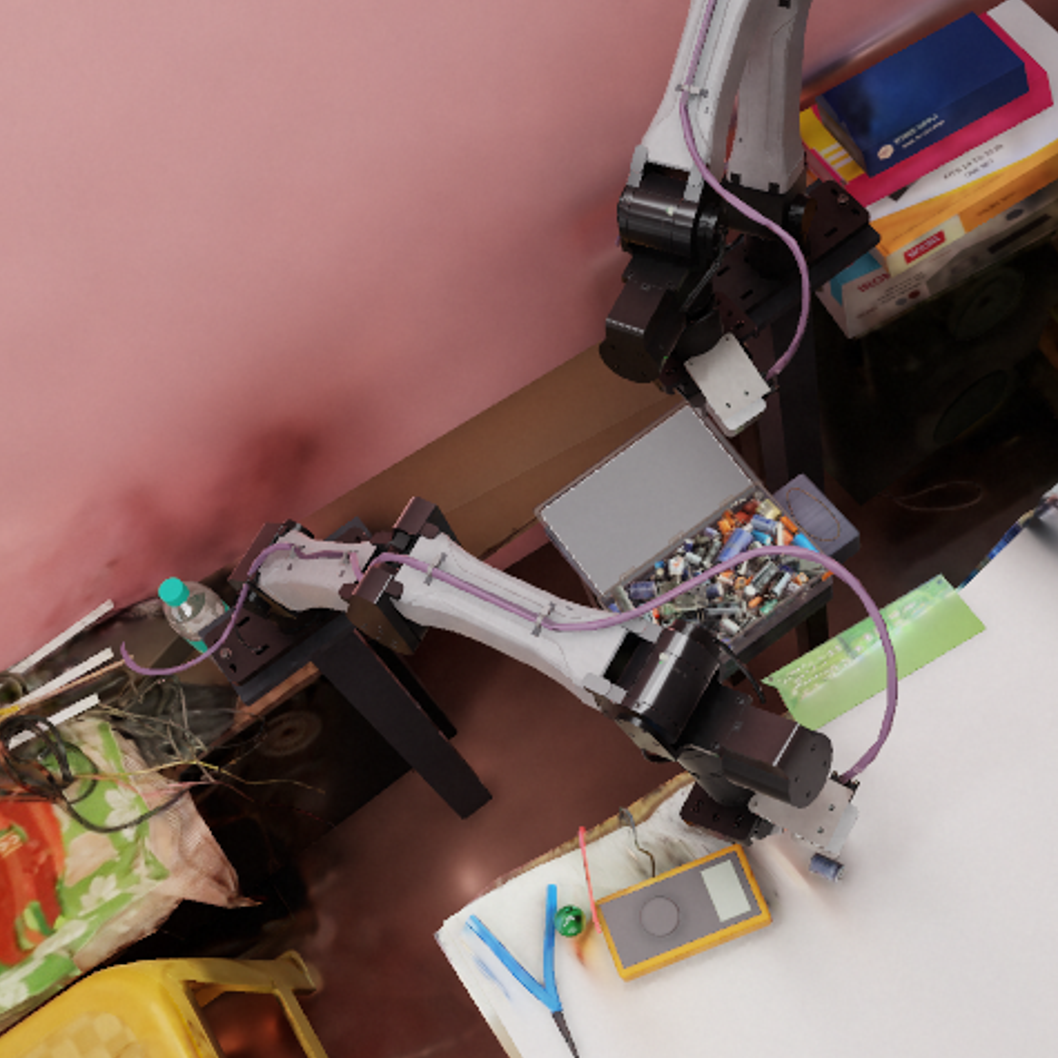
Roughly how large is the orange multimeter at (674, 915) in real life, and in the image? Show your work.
Physical size ~ 13.5 cm
Edge pixels: (606, 943), (757, 882)
Size in pixels = sqrt((757 - 606)**2 + (943 - 882)**2) = 163 px
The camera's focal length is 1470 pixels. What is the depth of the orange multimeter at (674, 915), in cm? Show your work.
Distance from the camera = focal length * physical size / size in pixels = 1470 * 13.5 / 163 = 121.7 cm
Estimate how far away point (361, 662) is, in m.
1.650
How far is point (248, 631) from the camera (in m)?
1.513
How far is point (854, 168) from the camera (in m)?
1.642
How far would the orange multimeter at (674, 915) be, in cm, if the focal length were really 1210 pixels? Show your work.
Distance from the camera = focal length * physical size / size in pixels = 1210 * 13.5 / 163 = 100.2 cm
